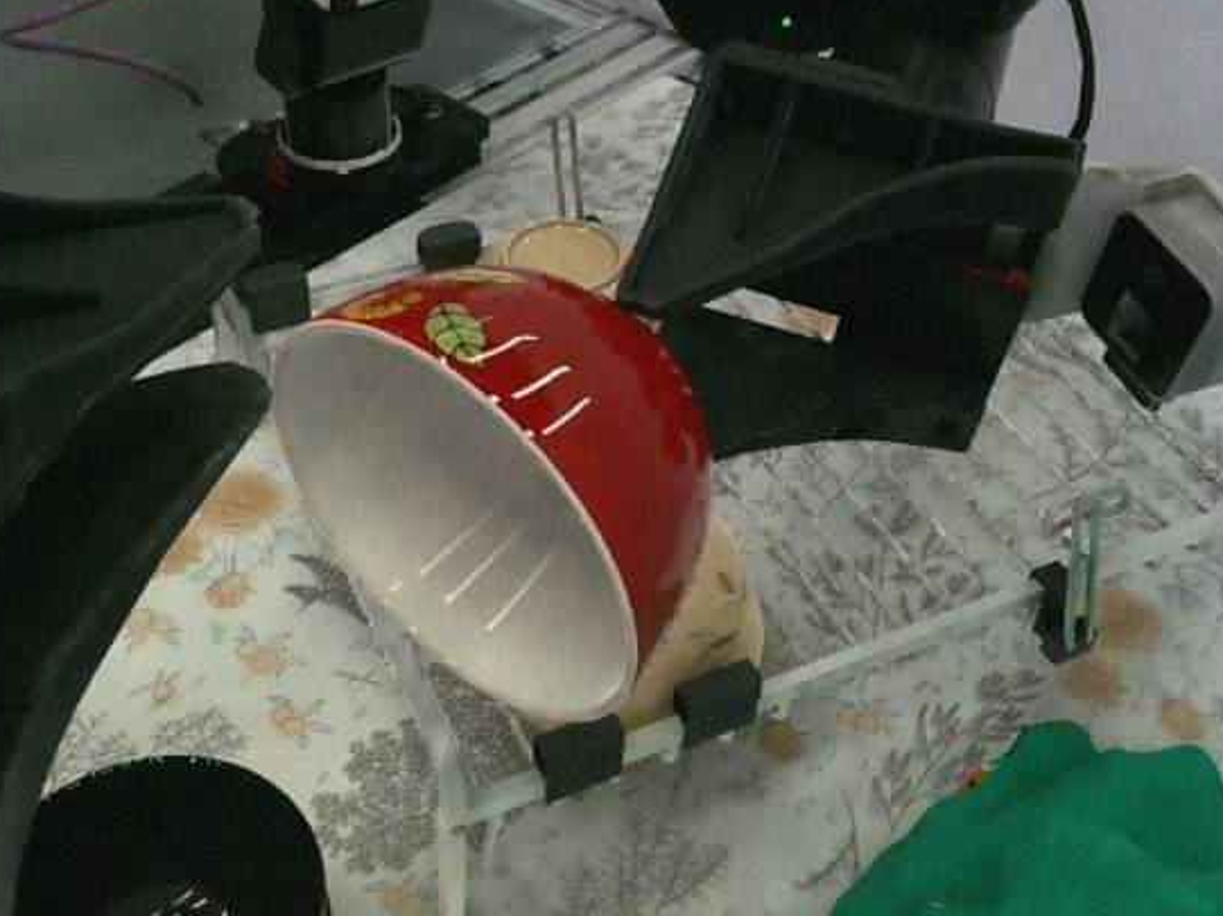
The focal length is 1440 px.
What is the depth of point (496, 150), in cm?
96.0
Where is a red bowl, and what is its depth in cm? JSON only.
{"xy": [552, 546], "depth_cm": 39.5}
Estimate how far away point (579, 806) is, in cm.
57.4
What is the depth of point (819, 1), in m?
0.489
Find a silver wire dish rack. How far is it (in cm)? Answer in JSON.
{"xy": [602, 745], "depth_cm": 49.4}
